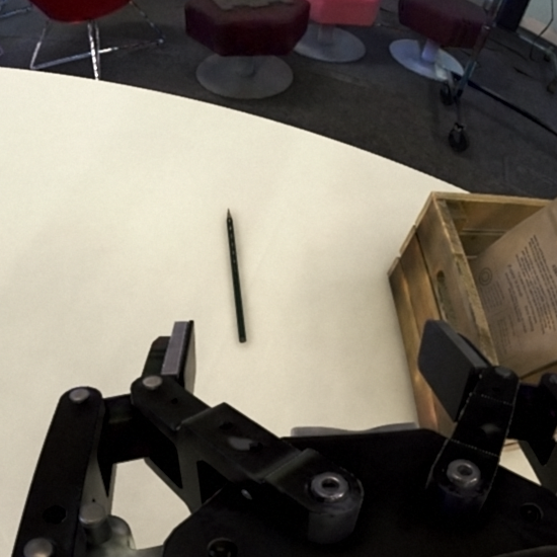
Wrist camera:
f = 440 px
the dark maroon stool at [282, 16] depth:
151.1cm.
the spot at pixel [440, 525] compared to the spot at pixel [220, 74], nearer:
The spot at pixel [440, 525].
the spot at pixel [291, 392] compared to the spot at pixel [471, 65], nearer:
The spot at pixel [291, 392].
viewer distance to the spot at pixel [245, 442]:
8.2cm.
